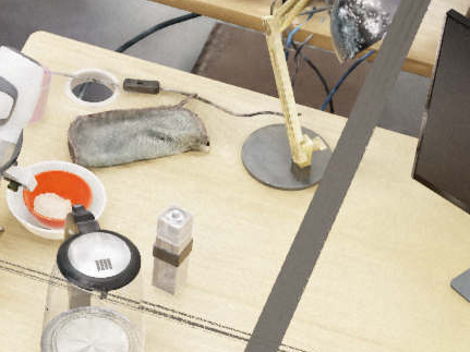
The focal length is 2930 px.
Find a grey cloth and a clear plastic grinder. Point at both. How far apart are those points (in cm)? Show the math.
Grey cloth: pixel (92, 140), depth ≈ 476.1 cm
Clear plastic grinder: pixel (165, 265), depth ≈ 452.1 cm
Gap in the image plane ≈ 23.4 cm
Depth gap = 476.1 - 452.1 = 24.0 cm
Total distance = √(gap in the image plane² + depth gap²) = √(23.4² + 24.0²) = 33.5 cm
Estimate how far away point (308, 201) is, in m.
4.71
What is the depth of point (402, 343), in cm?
451.3
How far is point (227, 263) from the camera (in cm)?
461.3
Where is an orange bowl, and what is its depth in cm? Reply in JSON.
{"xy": [77, 192], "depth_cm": 466.1}
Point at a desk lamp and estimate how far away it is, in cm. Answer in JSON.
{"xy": [294, 144], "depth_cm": 468.0}
